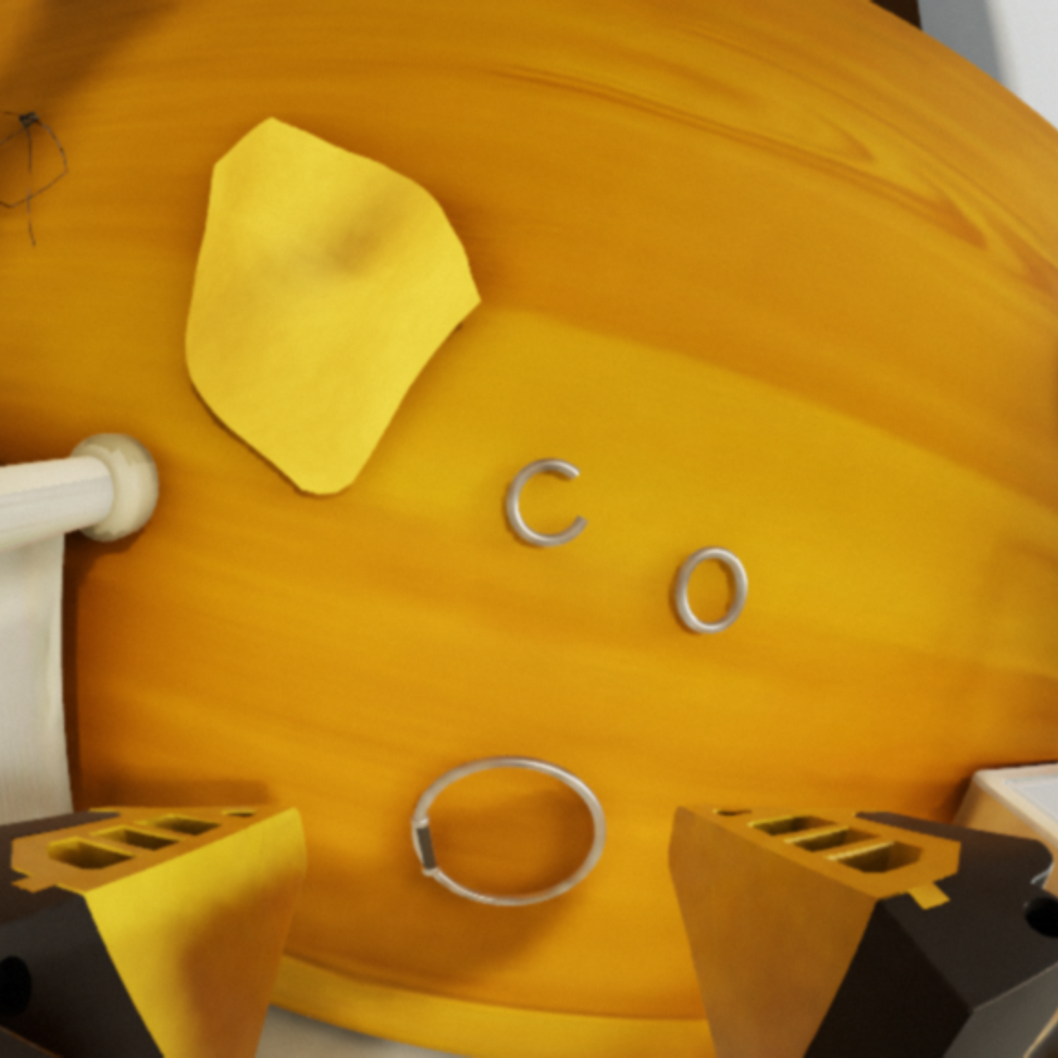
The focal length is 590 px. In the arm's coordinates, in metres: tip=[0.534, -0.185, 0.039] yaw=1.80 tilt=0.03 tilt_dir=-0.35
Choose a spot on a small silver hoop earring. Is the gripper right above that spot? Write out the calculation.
Small silver hoop earring: at (730, 621)
Where the gripper would land: (494, 747)
Gap right in the image ≈ 0.056 m
Gap up in the image ≈ 0.032 m
Image right, in the arm's axes = (cos(yaw), sin(yaw)) = (cos(1.80), sin(1.80)) = (-0.227, 0.974)
Image up, in the arm's axes = (-sin(yaw), cos(yaw)) = (-0.974, -0.227)
Move = gap right × image right + gap up × image up = 0.056 × (-0.227, 0.974) + 0.032 × (-0.974, -0.227) = (-0.044, 0.047) m
Goal = tip + move = (0.534, -0.185) + (-0.044, 0.047) = (0.490, -0.138) m
Length of the move = √((-0.044)² + 0.047²) = 0.064 m
Lined up (within 0.02 m)? 0.064 ≥ 0.02, so no
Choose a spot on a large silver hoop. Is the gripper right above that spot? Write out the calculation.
Large silver hoop: at (427, 844)
Where the gripper would land: (494, 747)
Gap right in the image ≈ -0.018 m
Gap up in the image ≈ -0.029 m
Image right, in the arm's axes = (cos(yaw), sin(yaw)) = (cos(1.80), sin(1.80)) = (-0.227, 0.974)
Image up, in the arm's axes = (-sin(yaw), cos(yaw)) = (-0.974, -0.227)
Move = gap right × image right + gap up × image up = -0.018 × (-0.227, 0.974) + (-0.029) × (-0.974, -0.227) = (0.032, -0.011) m
Goal = tip + move = (0.534, -0.185) + (0.032, -0.011) = (0.566, -0.196) m
Length of the move = √(0.032² + (-0.011)²) = 0.034 m
Lined up (within 0.02 m)? 0.034 ≥ 0.02, so no
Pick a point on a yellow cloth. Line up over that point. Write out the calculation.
Yellow cloth: at (333, 243)
Where the gripper would land: (494, 747)
Gap right in the image ≈ -0.036 m
Gap up in the image ≈ 0.120 m
Image right, in the arm's axes = (cos(yaw), sin(yaw)) = (cos(1.80), sin(1.80)) = (-0.227, 0.974)
Image up, in the arm's axes = (-sin(yaw), cos(yaw)) = (-0.974, -0.227)
Move = gap right × image right + gap up × image up = -0.036 × (-0.227, 0.974) + 0.120 × (-0.974, -0.227) = (-0.109, -0.062) m
Goal = tip + move = (0.534, -0.185) + (-0.109, -0.062) = (0.425, -0.247) m
Length of the move = √((-0.109)² + (-0.062)²) = 0.125 m
Already lined up (within 0.02 m)? 0.125 ≥ 0.02, so no
